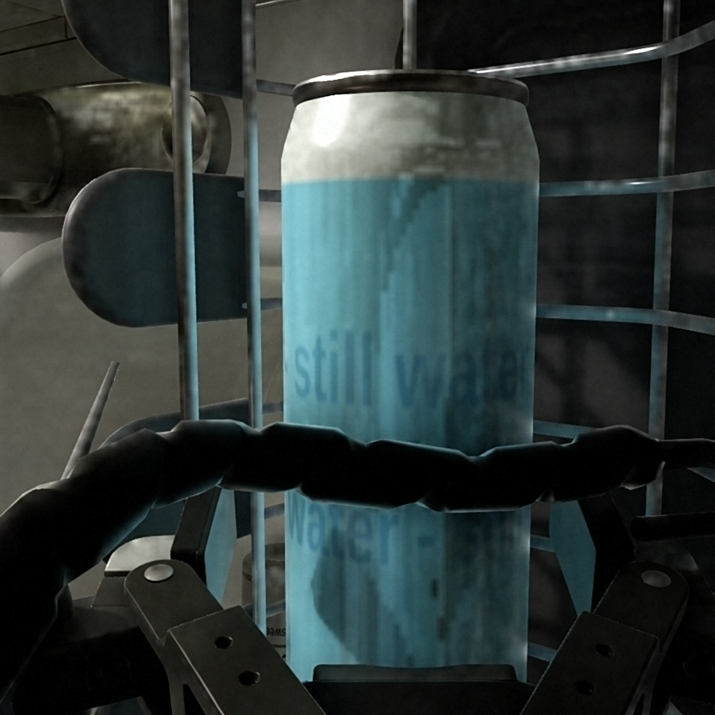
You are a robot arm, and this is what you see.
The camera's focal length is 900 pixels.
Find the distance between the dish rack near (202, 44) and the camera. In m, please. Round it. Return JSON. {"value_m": 0.23}
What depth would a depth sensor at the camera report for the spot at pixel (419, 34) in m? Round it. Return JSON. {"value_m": 0.27}
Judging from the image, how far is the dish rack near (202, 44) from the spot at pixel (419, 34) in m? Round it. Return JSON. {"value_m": 0.07}
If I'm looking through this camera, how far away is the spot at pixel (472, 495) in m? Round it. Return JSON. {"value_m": 0.15}
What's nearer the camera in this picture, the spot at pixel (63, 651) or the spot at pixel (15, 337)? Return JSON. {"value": "spot at pixel (63, 651)"}
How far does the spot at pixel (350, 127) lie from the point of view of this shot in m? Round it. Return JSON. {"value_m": 0.19}
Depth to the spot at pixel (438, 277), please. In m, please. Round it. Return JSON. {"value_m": 0.18}
